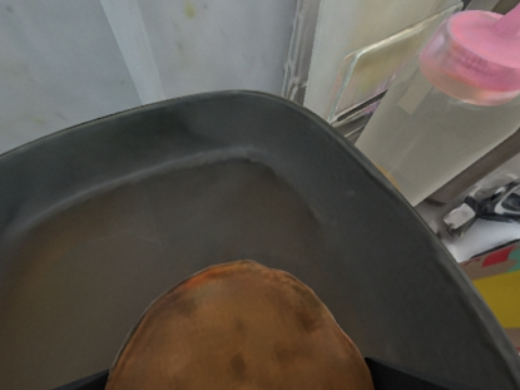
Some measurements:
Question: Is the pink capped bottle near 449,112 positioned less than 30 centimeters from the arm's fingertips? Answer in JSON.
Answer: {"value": true}

